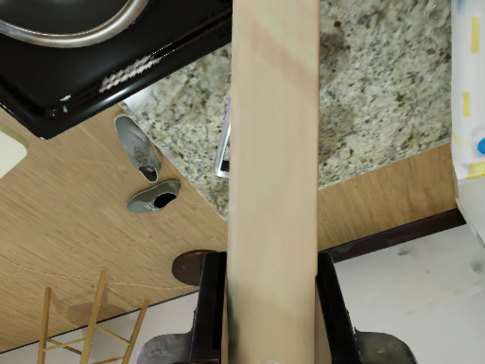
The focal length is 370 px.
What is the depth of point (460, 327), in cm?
166.0
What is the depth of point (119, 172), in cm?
163.5
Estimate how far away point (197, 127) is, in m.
0.45
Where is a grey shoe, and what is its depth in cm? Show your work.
Location: (151, 194)
Opposite edges: (149, 186), (160, 210)
Size in the image = √((160 − 149)² + (210 − 186)²) = 26 px
Physical size ≈ 12.2 cm
Depth = focal length × physical size / size in the image = 370 × 12.2 / 26 = 173.6 cm
